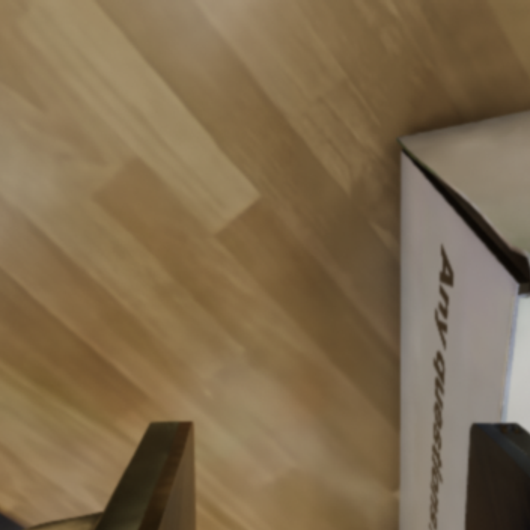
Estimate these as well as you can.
> Would you say the spot at pixel (330, 160) is less than 20 centimetres from the gripper's fingertips?
Yes
> What translation of the gripper, in its own frame, lands the fingertips on the spot at pixel (80, 27)?
Left by 7.4 centimetres, up by 10.7 centimetres, forward by 12.2 centimetres
> Give the horizontal offset in the image from the fingertips to the spot at pixel (416, 458).
Right by 6.3 centimetres
